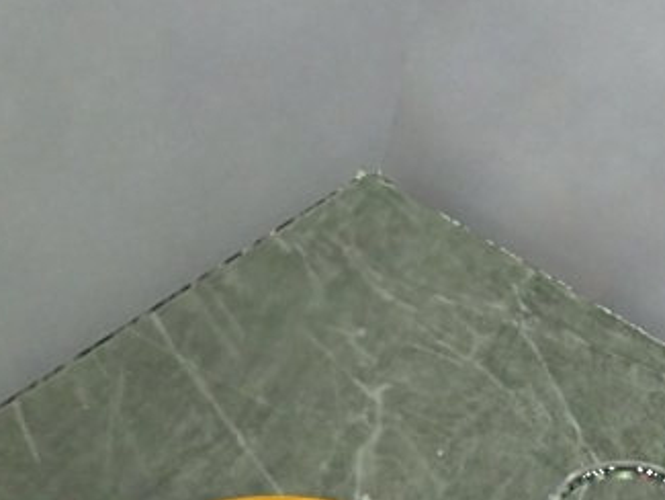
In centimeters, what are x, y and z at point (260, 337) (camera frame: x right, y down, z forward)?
(-6.2, 7.6, 66.1)

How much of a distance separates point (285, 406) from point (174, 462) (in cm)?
10.3

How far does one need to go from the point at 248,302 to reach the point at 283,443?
157 mm

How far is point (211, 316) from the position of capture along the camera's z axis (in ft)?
2.20

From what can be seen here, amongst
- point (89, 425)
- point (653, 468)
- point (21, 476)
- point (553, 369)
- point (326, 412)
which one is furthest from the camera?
point (553, 369)

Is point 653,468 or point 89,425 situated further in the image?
point 89,425

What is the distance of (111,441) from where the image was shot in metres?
0.55

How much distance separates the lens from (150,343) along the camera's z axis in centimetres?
63.6

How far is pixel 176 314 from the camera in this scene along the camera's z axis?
0.67 metres

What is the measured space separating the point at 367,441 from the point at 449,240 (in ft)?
0.92

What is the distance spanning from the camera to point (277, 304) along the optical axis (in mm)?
694

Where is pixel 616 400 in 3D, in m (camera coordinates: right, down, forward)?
(0.260, 0.139, 0.656)

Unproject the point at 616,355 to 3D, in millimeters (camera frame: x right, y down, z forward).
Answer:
(276, 104, 701)

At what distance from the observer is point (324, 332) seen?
0.68m

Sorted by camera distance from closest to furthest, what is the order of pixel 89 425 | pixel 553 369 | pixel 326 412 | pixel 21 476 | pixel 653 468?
1. pixel 653 468
2. pixel 21 476
3. pixel 89 425
4. pixel 326 412
5. pixel 553 369

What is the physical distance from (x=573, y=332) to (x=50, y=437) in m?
0.49

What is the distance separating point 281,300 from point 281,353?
2.57 inches

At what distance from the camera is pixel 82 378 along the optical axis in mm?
595

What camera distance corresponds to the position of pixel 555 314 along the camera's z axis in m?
0.73

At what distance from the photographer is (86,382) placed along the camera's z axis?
59.3 centimetres

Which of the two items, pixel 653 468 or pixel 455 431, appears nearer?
pixel 653 468

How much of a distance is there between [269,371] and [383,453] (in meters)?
0.12

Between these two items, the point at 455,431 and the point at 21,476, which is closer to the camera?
the point at 21,476
